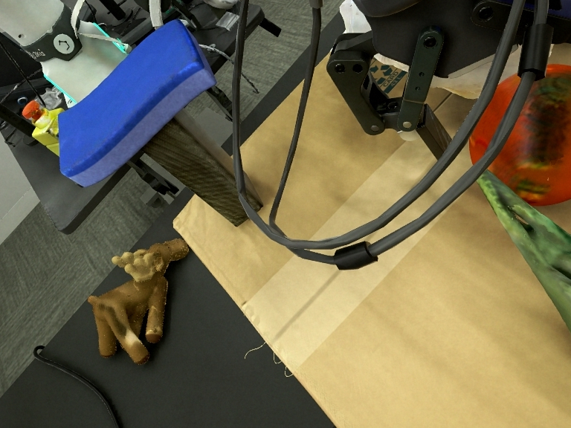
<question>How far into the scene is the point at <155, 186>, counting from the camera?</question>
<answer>80 cm</answer>
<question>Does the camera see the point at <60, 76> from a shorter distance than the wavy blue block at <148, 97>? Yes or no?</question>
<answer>no</answer>
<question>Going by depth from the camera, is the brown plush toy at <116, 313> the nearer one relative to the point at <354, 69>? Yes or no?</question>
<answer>no</answer>
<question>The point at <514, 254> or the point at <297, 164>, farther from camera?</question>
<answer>the point at <297, 164></answer>
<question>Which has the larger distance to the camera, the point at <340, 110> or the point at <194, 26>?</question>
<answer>the point at <194, 26></answer>
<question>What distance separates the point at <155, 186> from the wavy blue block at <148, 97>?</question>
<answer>59 cm</answer>
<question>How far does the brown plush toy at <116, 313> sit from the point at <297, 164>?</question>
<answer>44 cm</answer>
